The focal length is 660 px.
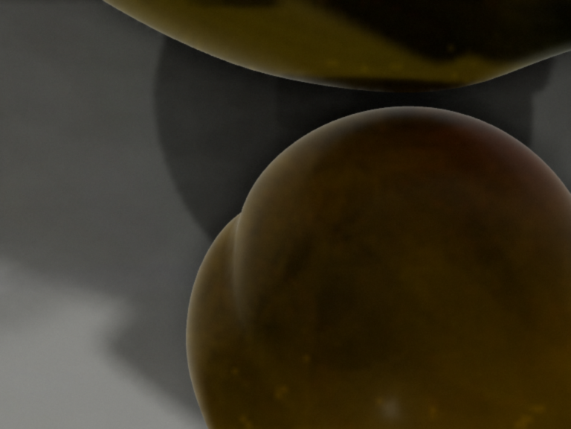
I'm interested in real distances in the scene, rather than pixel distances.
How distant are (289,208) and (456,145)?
0.85 inches

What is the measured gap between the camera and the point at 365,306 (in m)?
0.070

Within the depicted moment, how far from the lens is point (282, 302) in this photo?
0.074 meters

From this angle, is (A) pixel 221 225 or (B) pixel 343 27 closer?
(B) pixel 343 27

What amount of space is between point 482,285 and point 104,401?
4.15 inches

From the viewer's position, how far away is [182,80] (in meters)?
0.106

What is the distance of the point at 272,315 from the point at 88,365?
0.265 feet

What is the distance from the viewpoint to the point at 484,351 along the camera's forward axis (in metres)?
0.068

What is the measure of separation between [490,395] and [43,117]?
0.082 meters

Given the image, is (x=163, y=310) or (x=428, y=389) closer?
(x=428, y=389)

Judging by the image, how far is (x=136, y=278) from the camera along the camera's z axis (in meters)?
0.128

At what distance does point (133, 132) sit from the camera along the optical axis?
11.1 cm

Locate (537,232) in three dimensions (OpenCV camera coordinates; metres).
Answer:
(0.029, 0.002, 0.074)

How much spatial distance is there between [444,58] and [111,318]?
89mm

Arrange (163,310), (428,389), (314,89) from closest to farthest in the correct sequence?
(428,389) → (314,89) → (163,310)

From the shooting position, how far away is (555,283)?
73 mm

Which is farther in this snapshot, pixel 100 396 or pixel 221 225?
pixel 100 396

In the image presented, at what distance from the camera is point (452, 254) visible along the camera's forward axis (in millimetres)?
70

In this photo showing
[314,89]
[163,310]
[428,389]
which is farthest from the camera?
[163,310]

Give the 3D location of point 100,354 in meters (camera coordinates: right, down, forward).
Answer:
(-0.039, 0.030, 0.140)

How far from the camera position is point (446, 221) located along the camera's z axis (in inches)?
2.81

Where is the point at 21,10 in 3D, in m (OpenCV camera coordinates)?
(-0.040, -0.031, 0.100)
